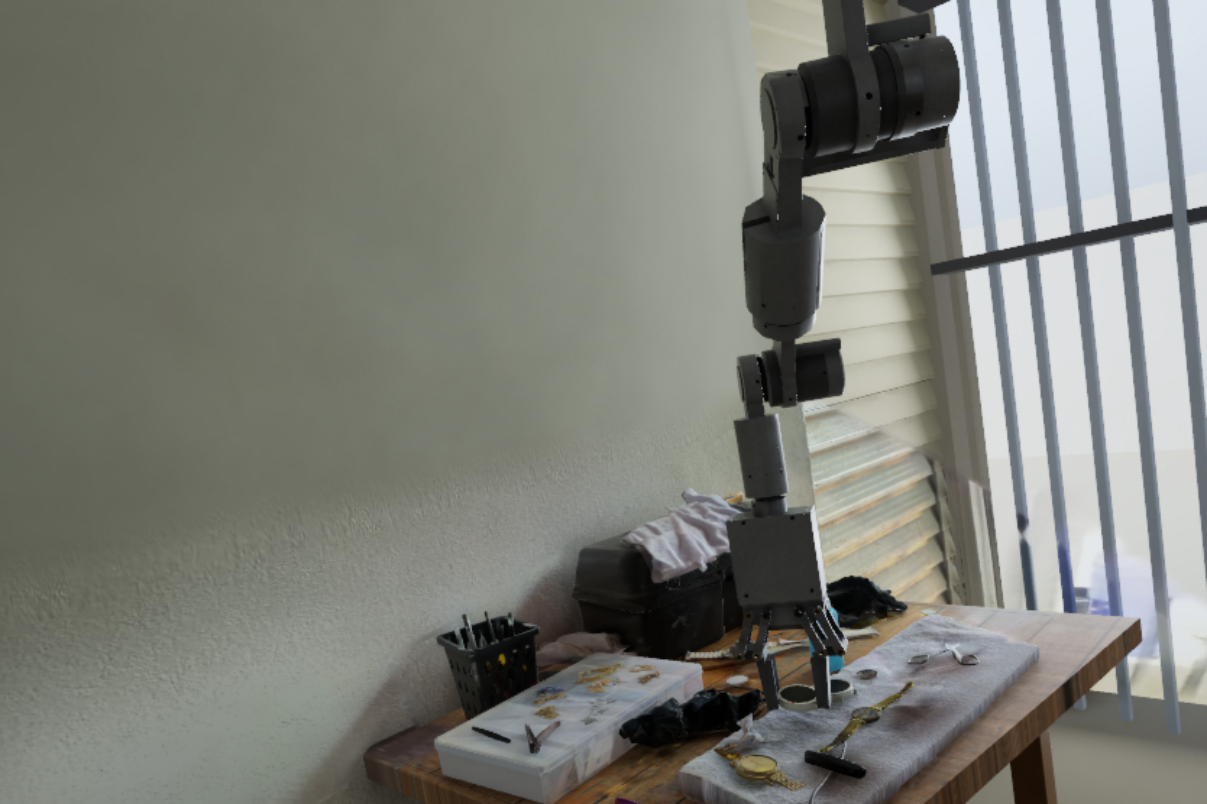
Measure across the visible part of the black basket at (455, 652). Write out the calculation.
Real size ≈ 11.8 cm
Opposite edges: (453, 677), (535, 647)
Apparent size = √((535 − 453)² + (677 − 647)²) = 87 px
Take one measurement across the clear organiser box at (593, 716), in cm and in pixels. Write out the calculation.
Real size ≈ 30.4 cm
Opposite edges: (471, 782), (693, 663)
Apparent size = √((693 − 471)² + (782 − 663)²) = 252 px
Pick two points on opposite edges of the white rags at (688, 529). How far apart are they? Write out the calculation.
Real size ≈ 10.2 cm
Opposite edges: (672, 509), (713, 561)
Apparent size = √((713 − 672)² + (561 − 509)²) = 66 px
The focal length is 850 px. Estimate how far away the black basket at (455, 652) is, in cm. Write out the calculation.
Distance from the camera = focal length × real size ÷ apparent size = 850 × 11.8 ÷ 87 = 115.3 cm
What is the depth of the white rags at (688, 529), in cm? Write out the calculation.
Distance from the camera = focal length × real size ÷ apparent size = 850 × 10.2 ÷ 66 = 131.4 cm
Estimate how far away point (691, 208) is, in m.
1.61
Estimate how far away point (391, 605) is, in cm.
112.0
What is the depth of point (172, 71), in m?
0.96
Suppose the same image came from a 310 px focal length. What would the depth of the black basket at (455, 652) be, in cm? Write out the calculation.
Distance from the camera = focal length × real size ÷ apparent size = 310 × 11.8 ÷ 87 = 42.0 cm
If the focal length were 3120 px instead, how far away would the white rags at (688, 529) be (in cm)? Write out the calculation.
Distance from the camera = focal length × real size ÷ apparent size = 3120 × 10.2 ÷ 66 = 482.2 cm
